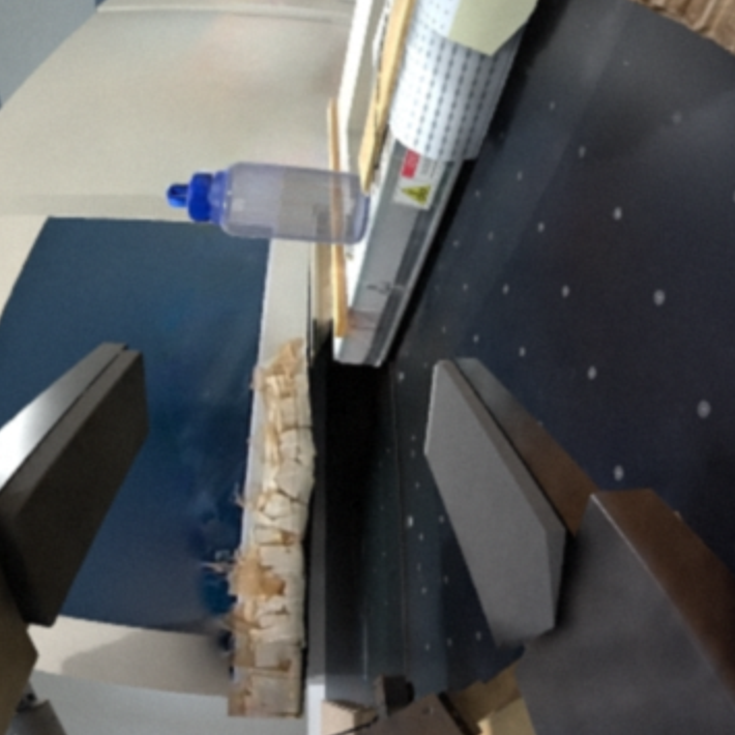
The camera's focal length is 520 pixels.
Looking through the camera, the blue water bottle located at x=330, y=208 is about 632 mm away.
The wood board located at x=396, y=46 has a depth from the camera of 468 mm.
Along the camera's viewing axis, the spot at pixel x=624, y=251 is 312 mm out.
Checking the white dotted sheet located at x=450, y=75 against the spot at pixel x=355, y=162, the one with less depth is the white dotted sheet located at x=450, y=75.
